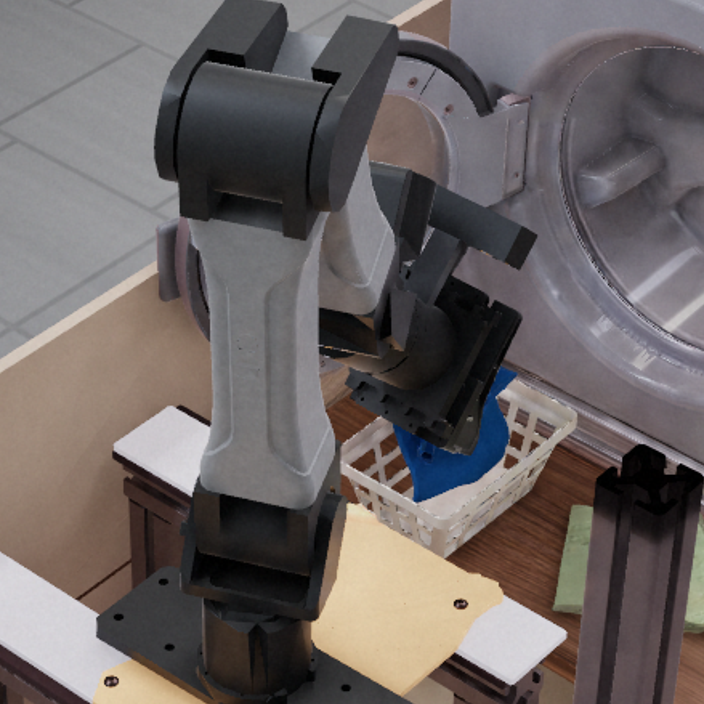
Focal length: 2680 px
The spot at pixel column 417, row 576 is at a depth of 1.64 m.
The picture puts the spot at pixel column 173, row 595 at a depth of 1.60 m.
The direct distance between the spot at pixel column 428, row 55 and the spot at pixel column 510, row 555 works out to 0.34 m.
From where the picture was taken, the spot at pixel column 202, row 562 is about 1.52 m away.
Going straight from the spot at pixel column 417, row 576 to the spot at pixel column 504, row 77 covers 0.36 m.
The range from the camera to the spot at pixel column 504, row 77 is 1.78 m.
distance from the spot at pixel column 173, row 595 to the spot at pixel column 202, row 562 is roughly 0.09 m
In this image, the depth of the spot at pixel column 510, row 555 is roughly 1.81 m.
